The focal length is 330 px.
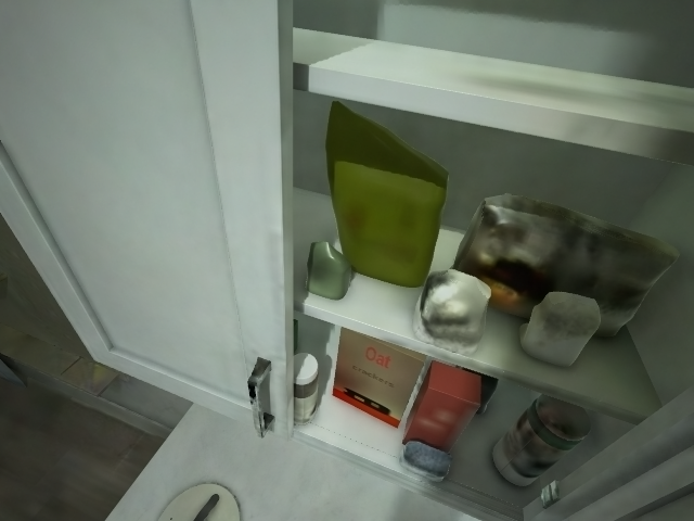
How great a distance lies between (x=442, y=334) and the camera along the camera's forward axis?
1.132 feet

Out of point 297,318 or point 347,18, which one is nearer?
point 347,18

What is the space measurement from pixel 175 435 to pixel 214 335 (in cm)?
79.6

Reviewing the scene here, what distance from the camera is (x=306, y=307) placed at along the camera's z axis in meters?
0.389

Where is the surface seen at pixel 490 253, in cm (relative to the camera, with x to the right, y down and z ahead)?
(16.4, -0.8, 37.7)

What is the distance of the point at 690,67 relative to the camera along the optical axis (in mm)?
359

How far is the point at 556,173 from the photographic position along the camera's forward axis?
1.506 feet

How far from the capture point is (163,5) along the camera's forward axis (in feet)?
0.678

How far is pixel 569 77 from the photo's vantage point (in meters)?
0.331

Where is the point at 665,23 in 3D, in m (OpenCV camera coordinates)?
(0.335, -0.249, 0.347)

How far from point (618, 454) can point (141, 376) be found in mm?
653

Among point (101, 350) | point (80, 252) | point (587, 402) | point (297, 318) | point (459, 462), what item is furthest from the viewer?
point (297, 318)

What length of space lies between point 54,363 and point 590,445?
1927mm

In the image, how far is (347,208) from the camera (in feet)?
1.281

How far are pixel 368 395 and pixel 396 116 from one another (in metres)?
0.430

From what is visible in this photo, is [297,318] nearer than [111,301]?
No

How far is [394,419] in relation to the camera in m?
0.528
